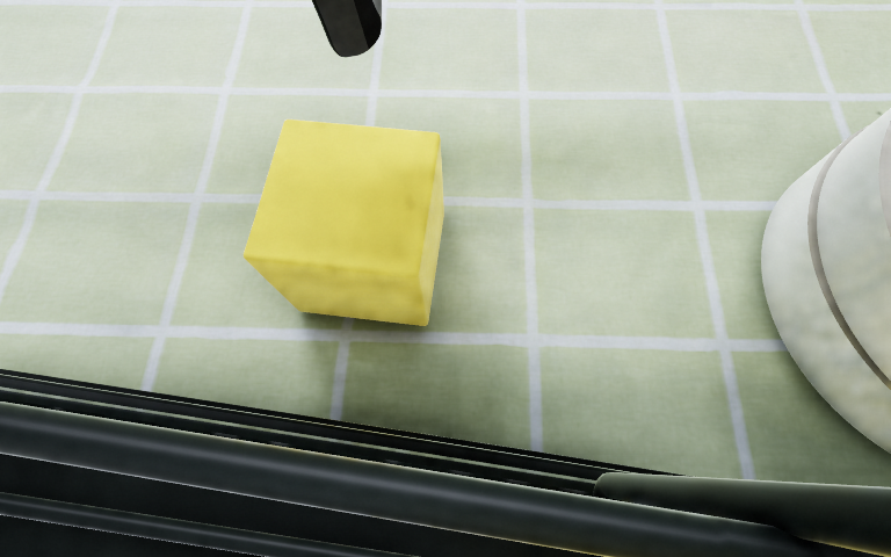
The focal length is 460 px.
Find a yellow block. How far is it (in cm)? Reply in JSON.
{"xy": [327, 209], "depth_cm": 9.1}
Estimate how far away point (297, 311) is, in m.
0.121
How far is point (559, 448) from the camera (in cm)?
10.7
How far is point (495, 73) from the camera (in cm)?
14.9
